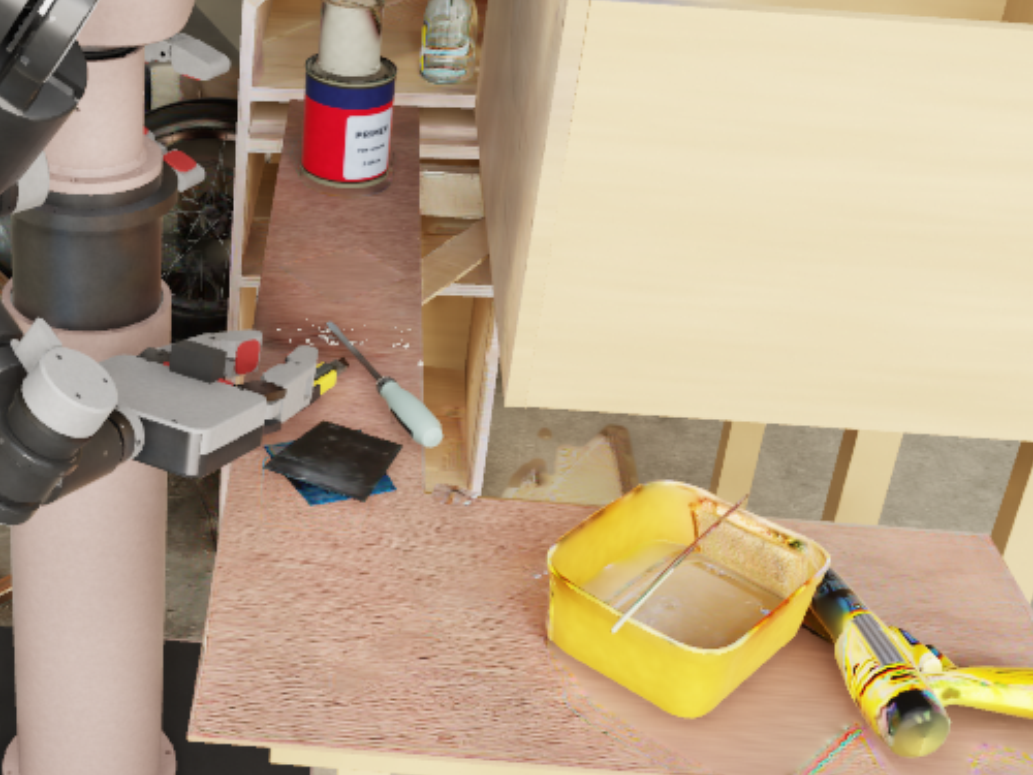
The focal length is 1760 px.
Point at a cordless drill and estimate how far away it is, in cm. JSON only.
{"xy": [897, 687], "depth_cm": 125.3}
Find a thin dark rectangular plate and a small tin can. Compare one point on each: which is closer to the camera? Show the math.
Thin dark rectangular plate: at (364, 463), depth ≈ 154.3 cm
Small tin can: at (358, 34), depth ≈ 197.1 cm
Depths: 154.3 < 197.1
Closer: thin dark rectangular plate
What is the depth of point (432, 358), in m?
3.001
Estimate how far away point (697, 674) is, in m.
1.256
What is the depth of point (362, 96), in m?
1.988
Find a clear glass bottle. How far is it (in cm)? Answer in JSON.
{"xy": [451, 17], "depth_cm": 231.7}
